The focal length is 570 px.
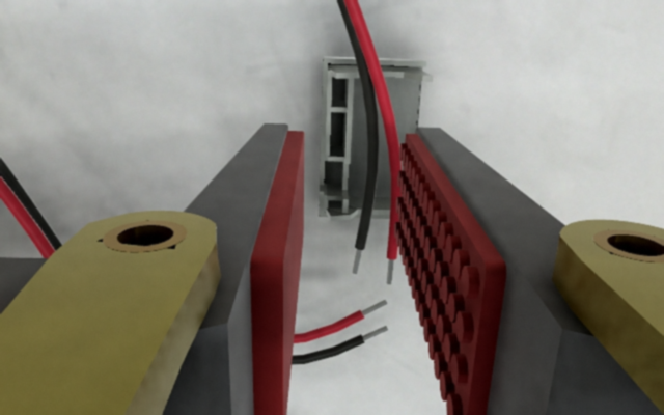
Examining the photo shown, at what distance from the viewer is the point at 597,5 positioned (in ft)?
0.45

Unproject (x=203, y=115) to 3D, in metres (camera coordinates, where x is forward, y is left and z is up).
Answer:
(0.146, 0.033, 0.024)

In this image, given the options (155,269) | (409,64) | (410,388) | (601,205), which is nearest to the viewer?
(155,269)

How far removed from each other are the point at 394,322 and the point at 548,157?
6.4 cm

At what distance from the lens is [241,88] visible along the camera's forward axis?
143mm

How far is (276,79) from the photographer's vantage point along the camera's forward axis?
0.14 meters

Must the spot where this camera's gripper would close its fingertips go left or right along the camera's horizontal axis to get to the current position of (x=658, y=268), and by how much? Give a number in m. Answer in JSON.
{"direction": "right", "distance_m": 0.019}

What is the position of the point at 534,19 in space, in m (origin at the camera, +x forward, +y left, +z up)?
(0.139, -0.050, 0.046)

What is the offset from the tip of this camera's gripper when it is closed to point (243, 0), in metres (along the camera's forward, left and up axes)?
(0.031, 0.025, 0.047)

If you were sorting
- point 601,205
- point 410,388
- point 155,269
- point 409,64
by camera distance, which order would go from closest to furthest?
point 155,269, point 409,64, point 601,205, point 410,388

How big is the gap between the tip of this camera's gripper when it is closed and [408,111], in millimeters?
47

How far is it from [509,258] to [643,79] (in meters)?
0.12

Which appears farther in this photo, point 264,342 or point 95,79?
point 95,79

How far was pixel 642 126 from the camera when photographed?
0.486ft

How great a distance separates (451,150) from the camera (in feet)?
0.29

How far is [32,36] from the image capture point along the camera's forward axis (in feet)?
0.45

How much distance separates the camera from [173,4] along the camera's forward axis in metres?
0.14

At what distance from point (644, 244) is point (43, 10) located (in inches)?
5.54

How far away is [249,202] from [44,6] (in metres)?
0.11

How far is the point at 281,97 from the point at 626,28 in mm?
87

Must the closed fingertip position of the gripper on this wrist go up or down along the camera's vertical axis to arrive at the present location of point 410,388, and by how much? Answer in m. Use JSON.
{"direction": "down", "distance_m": 0.059}

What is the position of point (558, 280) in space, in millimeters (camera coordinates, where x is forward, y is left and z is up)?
(44, -18, -6)

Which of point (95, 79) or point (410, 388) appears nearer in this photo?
point (95, 79)

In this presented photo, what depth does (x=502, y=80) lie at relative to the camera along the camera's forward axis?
5.65 inches

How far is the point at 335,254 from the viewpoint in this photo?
6.29 inches

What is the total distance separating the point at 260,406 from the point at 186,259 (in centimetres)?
2.5

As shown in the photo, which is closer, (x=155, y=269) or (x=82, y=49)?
(x=155, y=269)
